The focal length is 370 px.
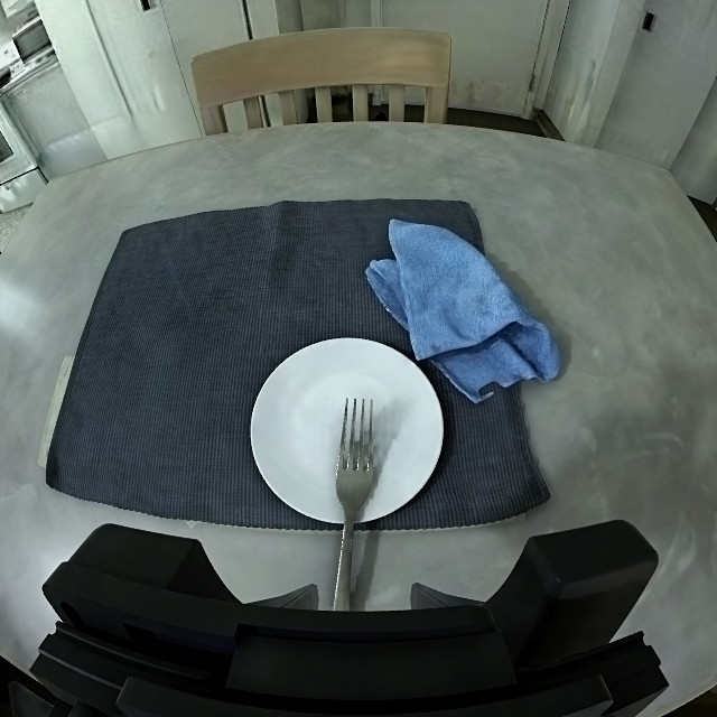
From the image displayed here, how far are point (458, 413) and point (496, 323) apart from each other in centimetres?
7.4

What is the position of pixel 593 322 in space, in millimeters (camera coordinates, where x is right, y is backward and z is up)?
(227, -310, 35)

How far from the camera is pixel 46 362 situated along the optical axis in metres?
0.311

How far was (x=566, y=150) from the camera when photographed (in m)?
0.450

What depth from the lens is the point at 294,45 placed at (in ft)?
1.422

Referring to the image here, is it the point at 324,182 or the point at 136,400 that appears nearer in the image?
the point at 136,400

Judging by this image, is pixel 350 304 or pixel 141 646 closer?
pixel 141 646

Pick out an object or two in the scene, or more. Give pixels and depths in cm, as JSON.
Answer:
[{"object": "wooden chair", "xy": [333, 63], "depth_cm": 46.3}, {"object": "blue cloth", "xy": [459, 315], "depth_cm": 27.8}, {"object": "silver fork", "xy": [356, 484], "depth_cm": 24.1}]

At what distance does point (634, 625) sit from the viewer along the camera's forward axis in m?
0.184

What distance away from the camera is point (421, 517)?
0.786 feet

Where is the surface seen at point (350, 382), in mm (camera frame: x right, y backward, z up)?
(-6, -280, -18)

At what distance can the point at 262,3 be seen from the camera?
1000mm

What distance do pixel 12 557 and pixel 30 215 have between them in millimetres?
573

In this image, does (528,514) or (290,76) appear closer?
(528,514)

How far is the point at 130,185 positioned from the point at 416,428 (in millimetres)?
526

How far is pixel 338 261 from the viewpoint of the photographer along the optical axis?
34.4 cm

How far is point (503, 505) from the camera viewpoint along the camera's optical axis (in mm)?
239

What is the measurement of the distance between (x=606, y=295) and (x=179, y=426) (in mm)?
424
